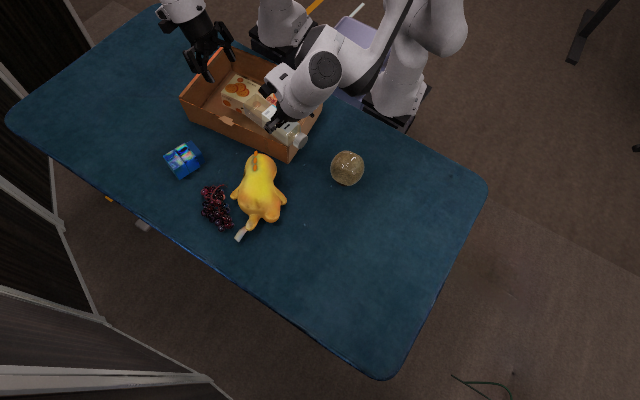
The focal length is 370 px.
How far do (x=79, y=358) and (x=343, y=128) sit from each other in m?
0.93

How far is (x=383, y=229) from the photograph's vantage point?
3.584 feet

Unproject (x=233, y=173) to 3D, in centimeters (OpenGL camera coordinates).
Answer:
(-26.4, 8.1, -113.1)

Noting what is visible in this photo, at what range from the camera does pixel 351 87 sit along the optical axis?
81.5 centimetres

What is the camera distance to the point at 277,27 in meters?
1.28

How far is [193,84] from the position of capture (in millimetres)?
1130

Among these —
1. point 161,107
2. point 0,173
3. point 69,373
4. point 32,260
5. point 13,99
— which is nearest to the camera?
point 69,373

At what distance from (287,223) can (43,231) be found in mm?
1132

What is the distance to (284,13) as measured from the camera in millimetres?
1247

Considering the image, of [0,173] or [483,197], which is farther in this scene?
[0,173]

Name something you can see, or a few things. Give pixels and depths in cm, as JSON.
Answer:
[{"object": "yellow plush toy", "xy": [255, 192], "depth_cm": 100.5}, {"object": "blue box", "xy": [180, 162], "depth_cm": 106.3}]

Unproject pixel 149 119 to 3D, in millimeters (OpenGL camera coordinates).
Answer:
(-547, 258, -1190)

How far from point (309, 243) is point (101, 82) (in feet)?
2.91

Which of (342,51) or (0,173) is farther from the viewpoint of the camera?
(0,173)

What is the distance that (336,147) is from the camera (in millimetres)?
1202

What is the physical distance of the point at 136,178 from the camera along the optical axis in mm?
1098

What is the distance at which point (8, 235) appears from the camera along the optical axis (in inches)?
48.41

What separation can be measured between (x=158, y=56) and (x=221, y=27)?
18.80 inches
